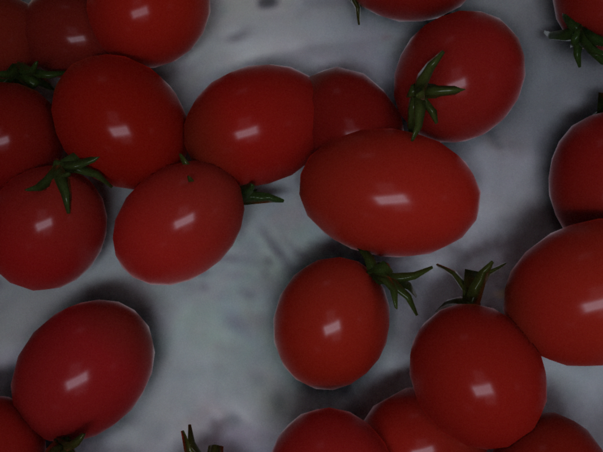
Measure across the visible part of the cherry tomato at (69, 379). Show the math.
Actual size ≈ 2.9 cm
Edges: (21, 415), (146, 324)
Size in pixels = sqrt((146 - 21)^2 + (415 - 324)^2) = 155 px
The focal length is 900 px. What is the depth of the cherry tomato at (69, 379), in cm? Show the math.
Depth = focal length * actual size / size in pixels = 900 * 2.9 / 155 = 16.8 cm
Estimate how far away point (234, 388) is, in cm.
19.5
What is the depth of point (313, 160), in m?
0.18
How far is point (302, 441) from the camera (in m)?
0.16
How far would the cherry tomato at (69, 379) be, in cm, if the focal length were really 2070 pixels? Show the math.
Depth = focal length * actual size / size in pixels = 2070 * 2.9 / 155 = 38.7 cm
